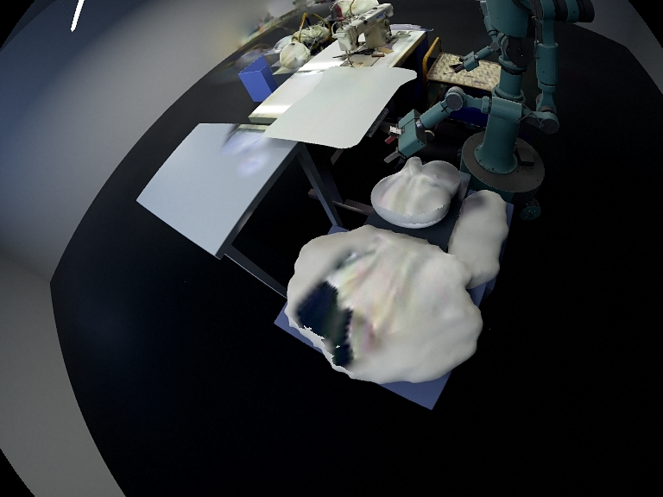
How far does the point at (531, 422) lie from the point of view of this shot? Round it.
Answer:
0.81 meters
Which of the white sewing machine @ (373, 27) or the point at (398, 248) is the shorter distance from the camera?
Answer:
the point at (398, 248)
camera to the point at (489, 126) distance pls
Round it.
Answer:
1.02 meters
What's the 3D distance the point at (371, 235) to the white sewing machine @ (373, 27)? Round it.
Answer:
1.13 meters
How far are the point at (338, 83) and the point at (366, 257) from each other? Round it.
Answer:
0.79 meters
Tell me if the point at (371, 235) is nearer to the camera than 0.4 meters.
Answer:
nope
For the point at (366, 257) and the point at (530, 148), whose distance to the camera is larger?
Answer:
the point at (530, 148)
i need the depth for the point at (338, 83)
Round it.
Answer:
1.04 meters
